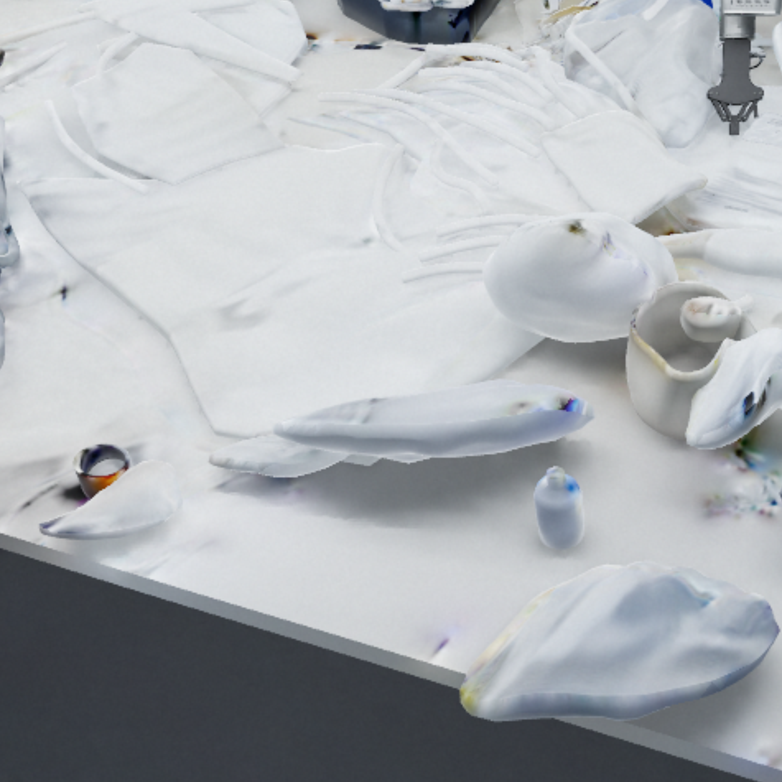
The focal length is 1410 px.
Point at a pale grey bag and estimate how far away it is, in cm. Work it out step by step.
Pixel: (581, 669)
Edges: (477, 657), (776, 625)
Span in the image = sqrt((776 - 477)^2 + (657 - 625)^2) = 301 px
Real span: about 34.3 cm
Distance = focal length * real span / span in the image = 1410 * 34.3 / 301 = 160.7 cm
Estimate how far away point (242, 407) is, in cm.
193.4
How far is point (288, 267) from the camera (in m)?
2.11
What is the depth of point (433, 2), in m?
2.52
